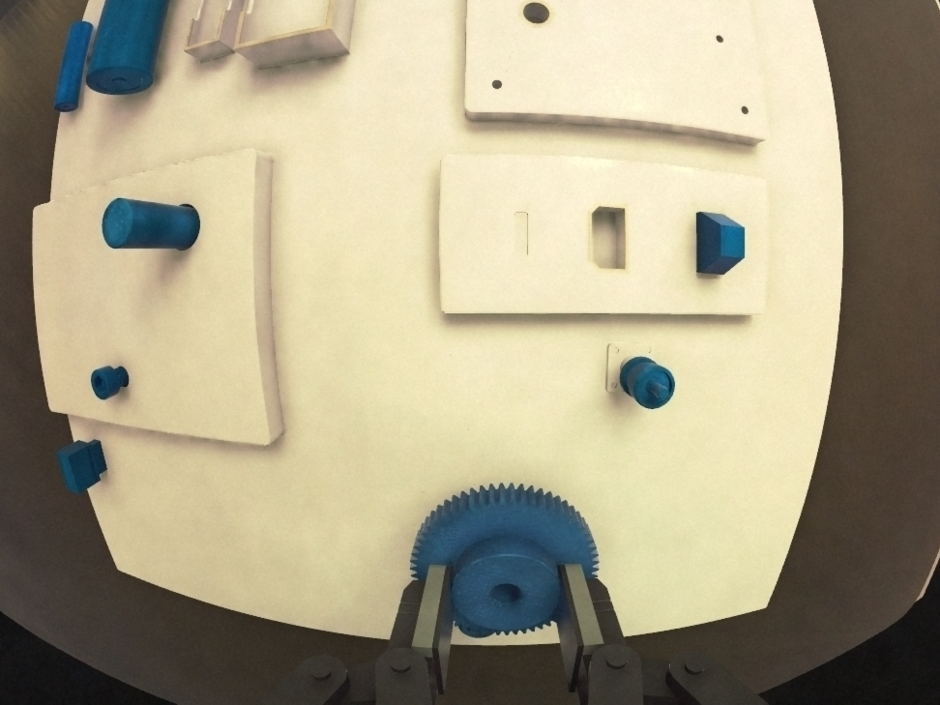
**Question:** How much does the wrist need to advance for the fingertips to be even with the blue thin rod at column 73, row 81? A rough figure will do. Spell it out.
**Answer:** Three centimetres.

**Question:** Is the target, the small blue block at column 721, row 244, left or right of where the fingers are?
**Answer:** Right.

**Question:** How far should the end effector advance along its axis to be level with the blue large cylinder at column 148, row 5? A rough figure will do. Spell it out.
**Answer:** Two centimetres.

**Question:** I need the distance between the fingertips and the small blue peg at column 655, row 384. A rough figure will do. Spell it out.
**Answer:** Eight centimetres.

